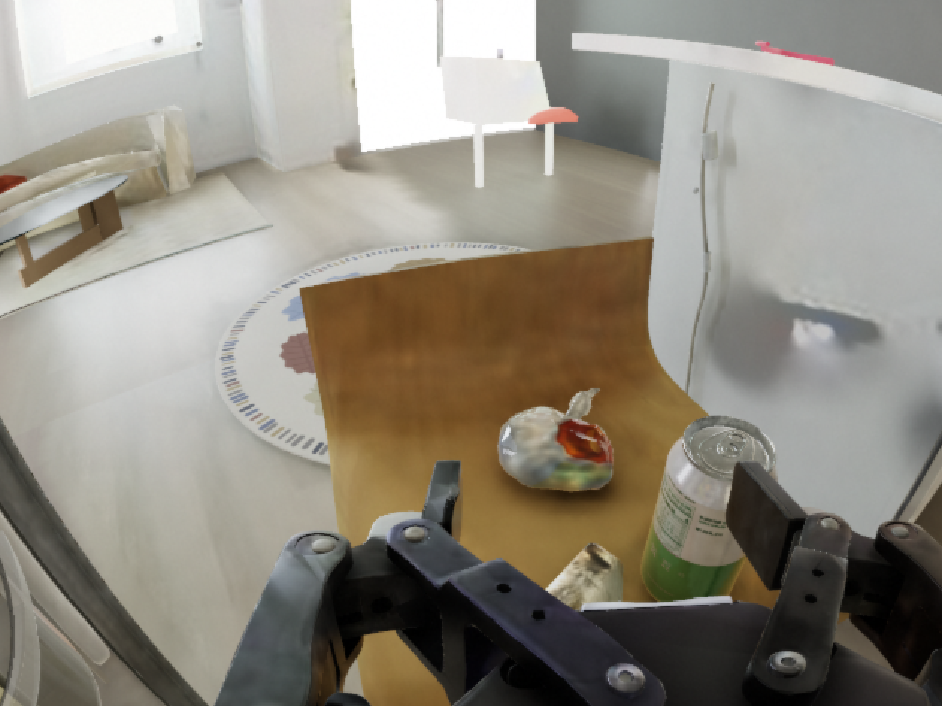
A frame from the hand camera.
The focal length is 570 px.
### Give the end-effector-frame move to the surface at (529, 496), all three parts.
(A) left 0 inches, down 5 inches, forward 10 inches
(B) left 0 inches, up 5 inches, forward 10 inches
A

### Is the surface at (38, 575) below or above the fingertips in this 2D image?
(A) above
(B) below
B

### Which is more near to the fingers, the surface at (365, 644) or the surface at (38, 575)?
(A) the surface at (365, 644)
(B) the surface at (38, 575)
A

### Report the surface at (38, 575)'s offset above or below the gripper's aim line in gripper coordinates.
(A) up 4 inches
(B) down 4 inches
B

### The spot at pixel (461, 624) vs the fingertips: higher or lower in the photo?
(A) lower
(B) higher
A

